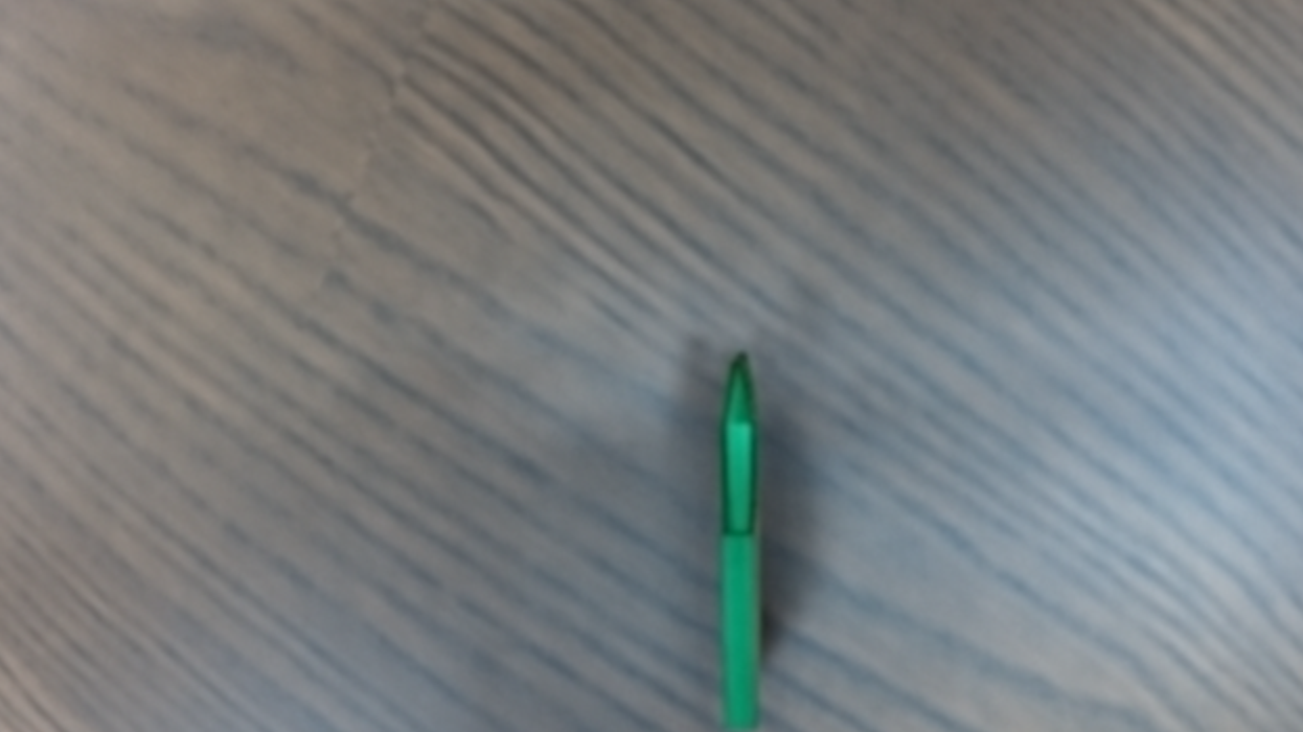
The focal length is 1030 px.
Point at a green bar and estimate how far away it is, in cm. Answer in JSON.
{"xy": [747, 599], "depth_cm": 12.7}
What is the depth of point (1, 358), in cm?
14.0
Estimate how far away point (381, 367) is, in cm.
14.2
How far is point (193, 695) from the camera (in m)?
0.15
